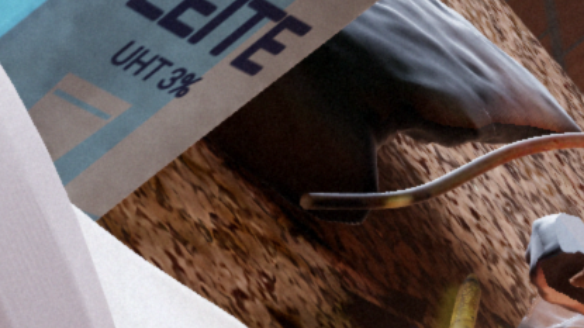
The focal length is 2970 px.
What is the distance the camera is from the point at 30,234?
0.320 metres

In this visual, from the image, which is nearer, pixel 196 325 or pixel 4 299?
pixel 4 299

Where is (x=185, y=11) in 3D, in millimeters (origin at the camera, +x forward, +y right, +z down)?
(598, -22, -31)

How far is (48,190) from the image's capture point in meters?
0.333

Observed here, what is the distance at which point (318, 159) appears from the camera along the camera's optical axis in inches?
44.75

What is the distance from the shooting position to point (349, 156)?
1.144 m

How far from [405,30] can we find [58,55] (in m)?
0.610

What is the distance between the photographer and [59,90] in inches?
23.63

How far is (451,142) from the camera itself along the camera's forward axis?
3.913 ft

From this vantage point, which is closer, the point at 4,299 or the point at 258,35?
the point at 4,299

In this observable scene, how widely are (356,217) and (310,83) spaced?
0.059 meters

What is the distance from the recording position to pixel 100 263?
0.453 m

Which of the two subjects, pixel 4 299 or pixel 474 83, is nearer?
pixel 4 299

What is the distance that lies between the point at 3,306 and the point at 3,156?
0.021 m

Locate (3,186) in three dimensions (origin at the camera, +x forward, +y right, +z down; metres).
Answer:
(0.319, -0.031, 0.002)

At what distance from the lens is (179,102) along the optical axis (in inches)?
24.61

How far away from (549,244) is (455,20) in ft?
1.131
